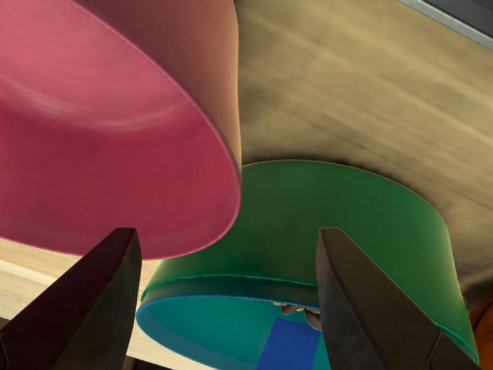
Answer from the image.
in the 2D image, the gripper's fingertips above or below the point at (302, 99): Below.
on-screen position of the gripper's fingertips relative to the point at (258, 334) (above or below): Above.
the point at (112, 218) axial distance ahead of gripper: 5 cm.
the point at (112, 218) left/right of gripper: Left.
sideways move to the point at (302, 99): 2 cm right.
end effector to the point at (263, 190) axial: 6 cm.
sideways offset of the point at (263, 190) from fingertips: 1 cm right.
